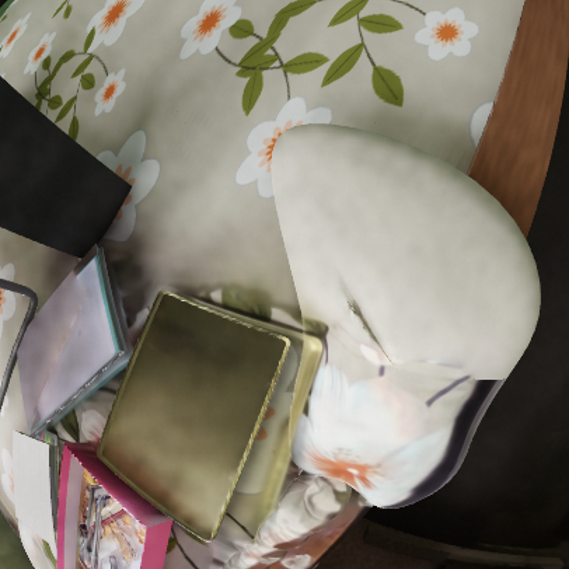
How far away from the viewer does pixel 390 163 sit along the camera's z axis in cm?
22.6

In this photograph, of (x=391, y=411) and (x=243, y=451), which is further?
(x=243, y=451)

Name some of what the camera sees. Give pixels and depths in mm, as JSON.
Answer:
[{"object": "pink open box", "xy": [133, 520], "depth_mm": 289}, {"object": "pillow", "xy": [412, 251], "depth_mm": 217}, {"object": "olive tin lid", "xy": [167, 386], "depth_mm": 328}]

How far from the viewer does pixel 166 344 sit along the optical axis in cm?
34.6

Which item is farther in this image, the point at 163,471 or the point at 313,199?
the point at 163,471

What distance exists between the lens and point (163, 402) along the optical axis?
0.322m

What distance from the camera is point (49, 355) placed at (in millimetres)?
408

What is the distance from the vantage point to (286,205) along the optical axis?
0.274 metres

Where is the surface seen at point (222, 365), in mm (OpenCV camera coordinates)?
(-61, 80, 317)

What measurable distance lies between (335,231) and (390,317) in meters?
0.074

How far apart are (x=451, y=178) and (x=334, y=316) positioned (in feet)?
0.490

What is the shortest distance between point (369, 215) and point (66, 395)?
43.2cm

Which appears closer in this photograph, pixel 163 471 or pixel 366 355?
pixel 366 355

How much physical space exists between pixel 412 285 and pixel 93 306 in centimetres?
38.1

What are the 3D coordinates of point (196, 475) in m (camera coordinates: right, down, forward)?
(-0.087, 0.190, 0.284)

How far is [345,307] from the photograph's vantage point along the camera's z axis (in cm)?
26.3

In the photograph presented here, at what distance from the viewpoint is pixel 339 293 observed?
0.819 feet

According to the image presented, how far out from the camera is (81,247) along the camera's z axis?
0.442 meters
